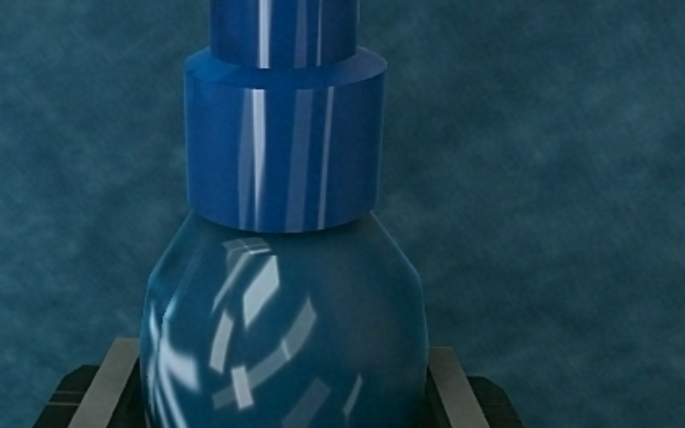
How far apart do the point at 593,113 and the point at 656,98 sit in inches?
0.52

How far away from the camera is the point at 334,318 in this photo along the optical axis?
0.116 m

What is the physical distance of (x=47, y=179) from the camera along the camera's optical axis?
0.210 meters

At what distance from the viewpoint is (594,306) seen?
22.8 centimetres

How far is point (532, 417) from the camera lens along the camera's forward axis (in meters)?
0.241

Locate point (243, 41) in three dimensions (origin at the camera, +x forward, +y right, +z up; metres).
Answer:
(0.110, -0.012, 0.020)

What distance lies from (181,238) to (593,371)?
14.4 cm

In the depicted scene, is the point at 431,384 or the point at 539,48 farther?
the point at 539,48

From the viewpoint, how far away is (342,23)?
112mm

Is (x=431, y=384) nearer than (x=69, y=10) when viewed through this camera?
Yes

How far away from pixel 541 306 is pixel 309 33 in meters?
0.136

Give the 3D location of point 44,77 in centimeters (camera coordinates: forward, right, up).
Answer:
(20.0, -6.6, 3.0)

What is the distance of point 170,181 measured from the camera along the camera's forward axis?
0.211m

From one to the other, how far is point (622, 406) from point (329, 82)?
16.2 centimetres

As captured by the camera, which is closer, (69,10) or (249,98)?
(249,98)

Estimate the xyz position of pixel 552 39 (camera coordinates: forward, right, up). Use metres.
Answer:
(0.201, 0.044, 0.036)

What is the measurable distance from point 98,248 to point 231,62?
118 millimetres

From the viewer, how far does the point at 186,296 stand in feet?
0.390

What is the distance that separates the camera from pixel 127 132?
0.677ft

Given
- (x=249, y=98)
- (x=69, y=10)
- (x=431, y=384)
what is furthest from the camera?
(x=69, y=10)

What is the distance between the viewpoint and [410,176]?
212mm

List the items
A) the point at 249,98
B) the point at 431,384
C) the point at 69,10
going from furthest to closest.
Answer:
the point at 69,10
the point at 431,384
the point at 249,98

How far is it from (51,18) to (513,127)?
0.338 ft
